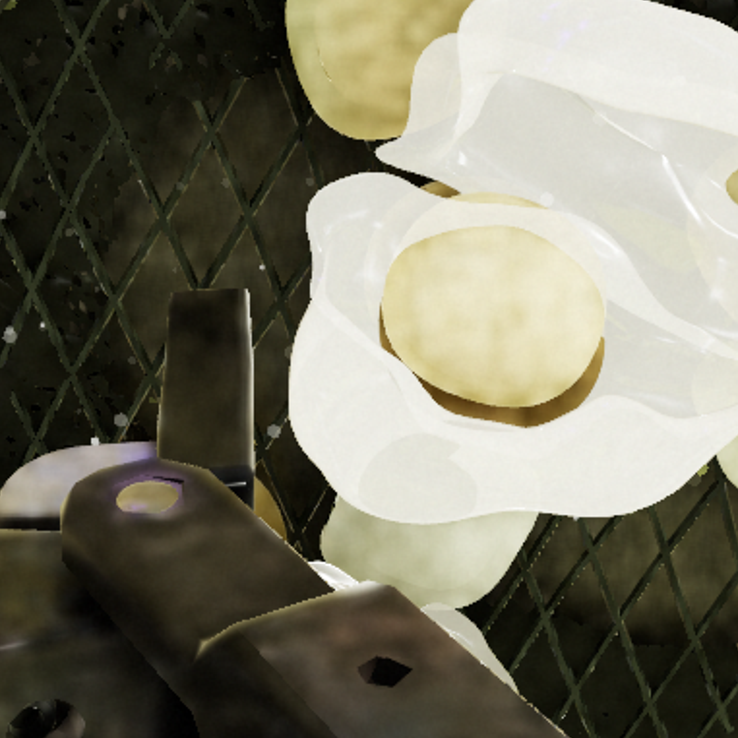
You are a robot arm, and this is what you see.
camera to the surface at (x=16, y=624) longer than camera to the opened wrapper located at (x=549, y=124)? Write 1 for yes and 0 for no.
0

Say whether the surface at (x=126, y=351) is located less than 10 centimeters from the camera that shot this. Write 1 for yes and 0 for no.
0

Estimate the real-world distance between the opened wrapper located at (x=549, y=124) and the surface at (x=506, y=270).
~1.7 centimeters.

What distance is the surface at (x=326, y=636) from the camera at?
~9.8 centimeters.

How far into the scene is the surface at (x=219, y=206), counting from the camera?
~20.5 centimeters.

